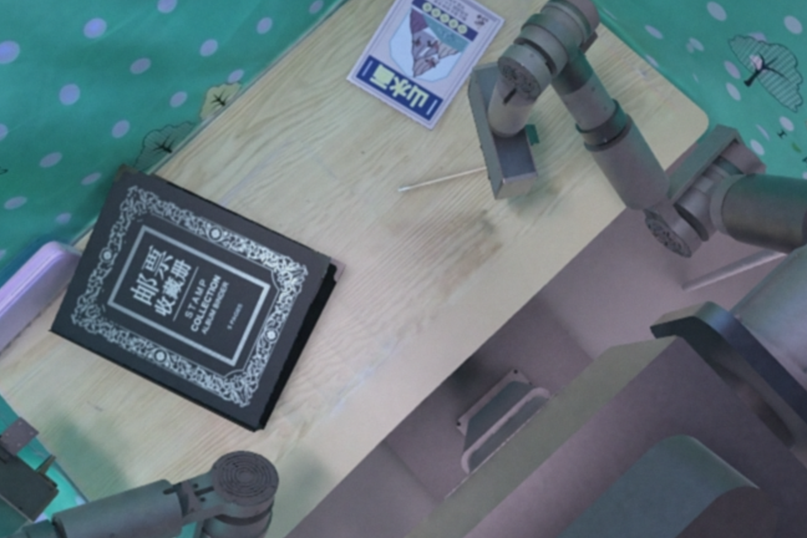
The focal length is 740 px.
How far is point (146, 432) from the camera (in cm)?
104.6
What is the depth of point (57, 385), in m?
1.06
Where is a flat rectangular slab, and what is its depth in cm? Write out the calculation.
Location: (443, 44)
Edges: (382, 22), (468, 76)
Size in pixels = √((468 − 382)² + (76 − 22)²) = 102 px
True size ≈ 15.5 cm
Distance = focal length × true size / size in pixels = 740 × 15.5 / 102 = 112.5 cm
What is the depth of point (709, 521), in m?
0.28
